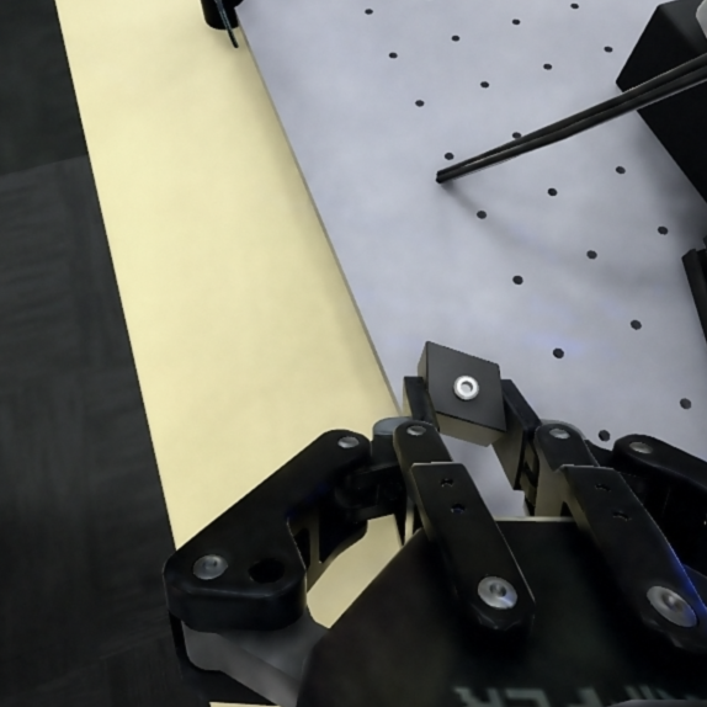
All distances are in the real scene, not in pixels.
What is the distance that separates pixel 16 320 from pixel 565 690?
4.378ft

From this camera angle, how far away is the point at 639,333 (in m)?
0.224

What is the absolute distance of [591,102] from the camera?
0.278 m

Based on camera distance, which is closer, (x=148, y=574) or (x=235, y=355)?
(x=235, y=355)

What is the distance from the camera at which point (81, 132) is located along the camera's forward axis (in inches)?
52.17

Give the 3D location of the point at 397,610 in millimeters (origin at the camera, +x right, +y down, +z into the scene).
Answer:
(7, 41, 74)

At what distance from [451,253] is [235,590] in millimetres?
202

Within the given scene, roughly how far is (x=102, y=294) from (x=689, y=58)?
3.867ft

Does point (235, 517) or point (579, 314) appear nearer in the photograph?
point (235, 517)

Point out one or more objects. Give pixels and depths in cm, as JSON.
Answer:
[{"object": "black block", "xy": [451, 379], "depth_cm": 15.4}]

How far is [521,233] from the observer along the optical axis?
0.246 m

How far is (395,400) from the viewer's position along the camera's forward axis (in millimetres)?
217

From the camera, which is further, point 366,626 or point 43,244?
point 43,244

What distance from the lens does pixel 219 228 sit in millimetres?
264

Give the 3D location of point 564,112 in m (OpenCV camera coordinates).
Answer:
(0.123, -0.139, 0.276)

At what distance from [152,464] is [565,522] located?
1.021 meters

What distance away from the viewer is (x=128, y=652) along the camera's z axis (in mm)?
854

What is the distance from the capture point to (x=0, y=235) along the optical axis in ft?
3.941
